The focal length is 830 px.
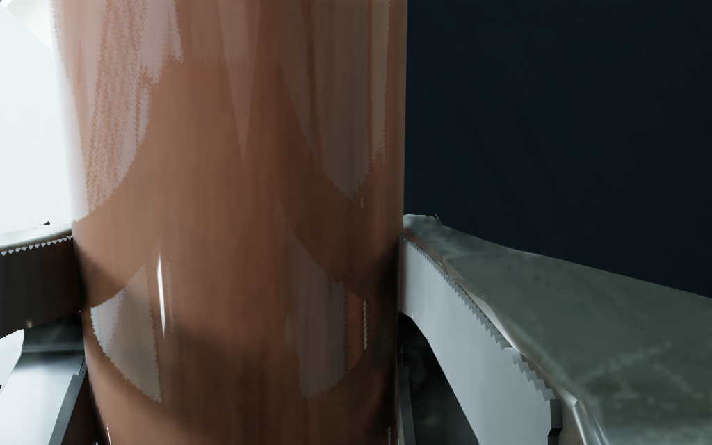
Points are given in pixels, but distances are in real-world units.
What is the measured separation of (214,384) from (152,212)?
0.057ft

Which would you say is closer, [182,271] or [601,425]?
[601,425]

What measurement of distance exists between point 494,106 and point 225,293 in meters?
0.474

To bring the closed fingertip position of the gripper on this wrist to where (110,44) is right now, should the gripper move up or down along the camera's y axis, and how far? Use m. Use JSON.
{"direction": "up", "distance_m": 0.021}

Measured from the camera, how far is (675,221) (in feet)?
1.726

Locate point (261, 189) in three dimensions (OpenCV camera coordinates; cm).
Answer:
(-0.8, -0.3, 7.4)

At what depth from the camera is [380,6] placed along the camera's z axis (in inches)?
2.99

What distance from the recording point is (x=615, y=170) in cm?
52.7

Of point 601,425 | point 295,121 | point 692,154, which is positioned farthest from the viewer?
point 692,154

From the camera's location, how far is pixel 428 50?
535mm

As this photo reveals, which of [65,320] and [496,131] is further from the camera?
[496,131]

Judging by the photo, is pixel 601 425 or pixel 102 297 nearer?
pixel 601 425

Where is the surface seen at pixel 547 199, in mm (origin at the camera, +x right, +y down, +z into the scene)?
(122, -15, 531)

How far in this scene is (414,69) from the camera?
1.760 feet

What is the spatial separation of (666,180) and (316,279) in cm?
48.8

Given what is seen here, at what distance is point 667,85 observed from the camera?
515 mm

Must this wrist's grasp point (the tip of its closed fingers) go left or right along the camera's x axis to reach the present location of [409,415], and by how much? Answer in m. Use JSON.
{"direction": "right", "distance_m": 0.018}

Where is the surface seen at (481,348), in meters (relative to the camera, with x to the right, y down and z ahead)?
(0.007, 0.007, 0.044)

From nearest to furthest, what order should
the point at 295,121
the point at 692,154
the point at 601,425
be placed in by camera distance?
the point at 601,425 → the point at 295,121 → the point at 692,154

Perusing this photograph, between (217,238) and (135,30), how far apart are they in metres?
0.019

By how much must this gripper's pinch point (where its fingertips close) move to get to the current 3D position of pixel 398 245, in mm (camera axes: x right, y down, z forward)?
(17, -3, -15)

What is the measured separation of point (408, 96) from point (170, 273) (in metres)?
0.472

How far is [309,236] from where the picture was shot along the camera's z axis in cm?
7.7

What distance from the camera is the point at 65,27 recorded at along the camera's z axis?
0.246ft

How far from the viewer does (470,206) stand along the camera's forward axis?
21.11 inches

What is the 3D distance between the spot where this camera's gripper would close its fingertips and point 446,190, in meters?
0.441
